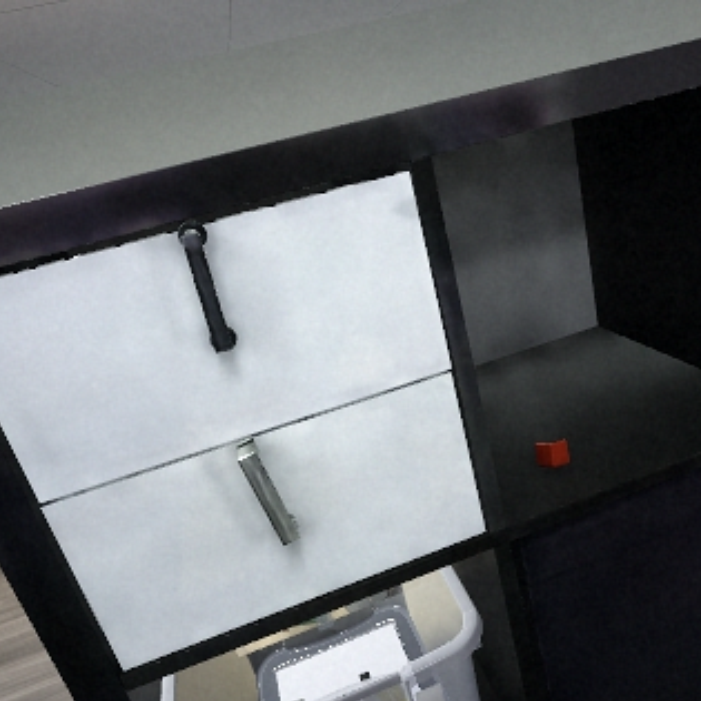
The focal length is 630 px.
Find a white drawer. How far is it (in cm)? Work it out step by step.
Position in the image: (314, 481)
Endpoints: (80, 587), (469, 459)
Apparent size = sqrt((469 - 80)^2 + (587 - 459)^2) = 410 px
True size ≈ 32.8 cm
Depth = focal length * true size / apparent size = 630 * 32.8 / 410 = 50.4 cm
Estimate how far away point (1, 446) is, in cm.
44.1
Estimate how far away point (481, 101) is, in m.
0.462
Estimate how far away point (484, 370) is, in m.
0.930
